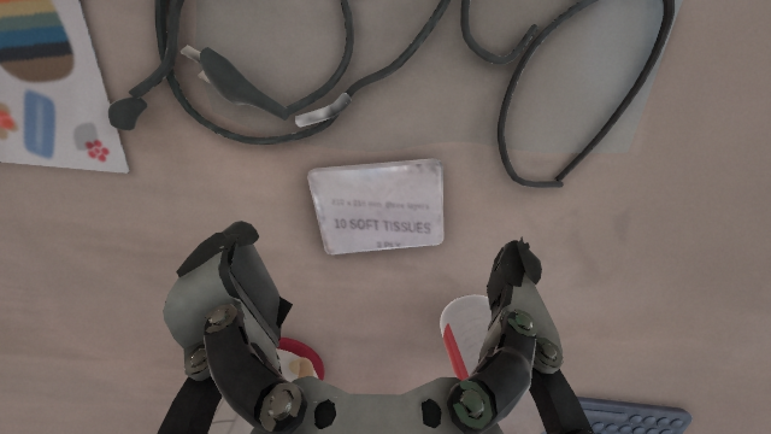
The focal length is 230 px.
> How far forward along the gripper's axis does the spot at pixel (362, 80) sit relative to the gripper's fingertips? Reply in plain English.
The fingertips would draw even with the spot at pixel (362, 80) after a forward move of 6.5 cm.
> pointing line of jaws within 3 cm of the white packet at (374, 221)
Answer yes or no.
yes
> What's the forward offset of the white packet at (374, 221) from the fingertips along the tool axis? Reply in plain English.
The along-axis distance from the fingertips to the white packet at (374, 221) works out to 2.9 cm.
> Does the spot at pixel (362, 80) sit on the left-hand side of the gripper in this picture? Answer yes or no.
yes
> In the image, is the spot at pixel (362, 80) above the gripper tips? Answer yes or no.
Yes.
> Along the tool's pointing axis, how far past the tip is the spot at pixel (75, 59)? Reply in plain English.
Measured along the approach axis, the fingertips are short of the spot at pixel (75, 59) by 7.7 cm.
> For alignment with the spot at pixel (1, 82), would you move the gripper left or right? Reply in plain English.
To bring the tool in line with the spot at pixel (1, 82), nudge it left.
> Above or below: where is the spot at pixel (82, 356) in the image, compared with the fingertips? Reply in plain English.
The spot at pixel (82, 356) appears below the fingertips in the image.
